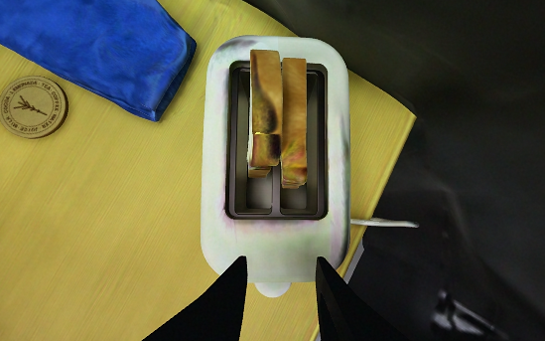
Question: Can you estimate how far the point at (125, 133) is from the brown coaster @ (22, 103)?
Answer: 15.1 centimeters

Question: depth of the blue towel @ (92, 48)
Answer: 35.2 centimeters

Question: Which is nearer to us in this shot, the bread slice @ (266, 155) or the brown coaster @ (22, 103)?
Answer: The bread slice

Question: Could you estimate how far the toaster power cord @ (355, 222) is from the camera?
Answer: 33.5 centimeters

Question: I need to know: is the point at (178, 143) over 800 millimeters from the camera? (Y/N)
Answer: N

